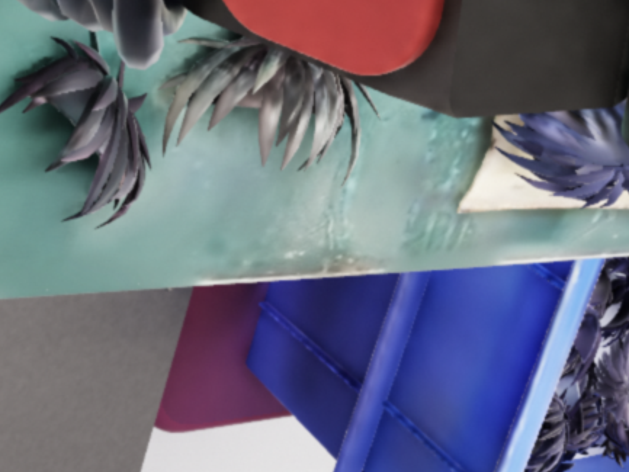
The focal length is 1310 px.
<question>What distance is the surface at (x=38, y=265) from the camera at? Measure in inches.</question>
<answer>15.7 in</answer>
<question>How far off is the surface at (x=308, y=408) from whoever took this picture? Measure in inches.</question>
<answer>36.0 in</answer>
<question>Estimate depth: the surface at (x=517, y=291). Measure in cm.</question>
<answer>77.3 cm</answer>
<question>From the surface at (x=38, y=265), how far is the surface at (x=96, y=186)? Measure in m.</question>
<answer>0.052 m</answer>
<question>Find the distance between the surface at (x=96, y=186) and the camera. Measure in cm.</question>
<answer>35.9 cm</answer>
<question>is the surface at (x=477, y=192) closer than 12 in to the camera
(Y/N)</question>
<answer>N</answer>
